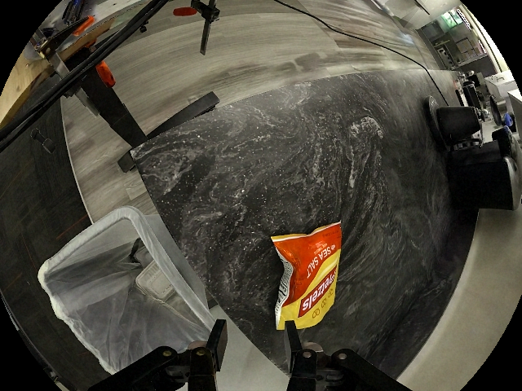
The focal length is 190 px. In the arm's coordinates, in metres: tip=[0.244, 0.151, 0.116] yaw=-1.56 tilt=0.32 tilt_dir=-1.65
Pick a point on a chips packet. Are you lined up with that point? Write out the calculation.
Chips packet: pixel (312, 276)
Going straight down, the gripper lands at: (232, 284)
Error right in the image ≈ 0.084 m
Error up in the image ≈ 0.014 m
Image right, in the arm's axes = (cos(yaw), sin(yaw)) = (cos(-1.56), sin(-1.56)) = (0.011, -1.000)
Image up, in the arm's axes = (-sin(yaw), cos(yaw)) = (1.000, 0.011)
Move = error right * image right + error up * image up = 0.084 * (0.011, -1.000) + 0.014 * (1.000, 0.011) = (0.015, -0.084) m
Target = tip + move = (0.244, 0.151) + (0.015, -0.084) = (0.259, 0.067) m
Length of the move = sqrt(0.015^2 + (-0.084)^2) = 0.085 m
Lined up (within 0.02 m)? 0.085 >= 0.02, so no
